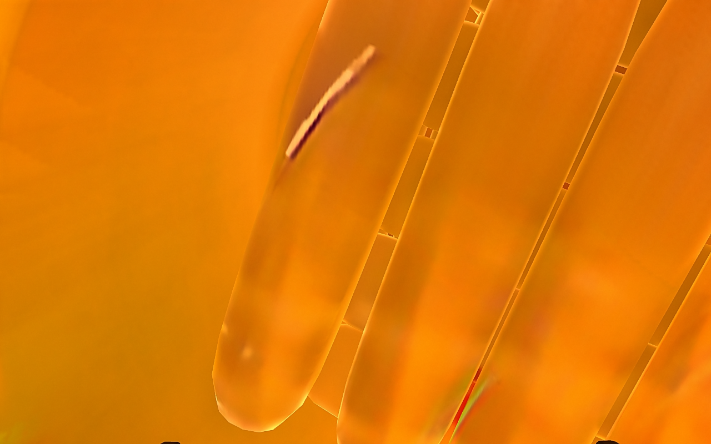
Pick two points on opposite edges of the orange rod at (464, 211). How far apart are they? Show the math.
Actual size: about 5.0 cm
Edges: (415, 192), (537, 241)
Size in pixels = sqrt((537 - 415)^2 + (241 - 192)^2) = 131 px
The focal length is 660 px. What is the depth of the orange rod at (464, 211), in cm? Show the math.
Depth = focal length * actual size / size in pixels = 660 * 5.0 / 131 = 25.2 cm
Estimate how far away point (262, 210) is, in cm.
27.3
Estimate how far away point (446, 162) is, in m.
0.242
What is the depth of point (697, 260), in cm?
27.9
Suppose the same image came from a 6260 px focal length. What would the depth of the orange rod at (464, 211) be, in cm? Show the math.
Depth = focal length * actual size / size in pixels = 6260 * 5.0 / 131 = 238.9 cm
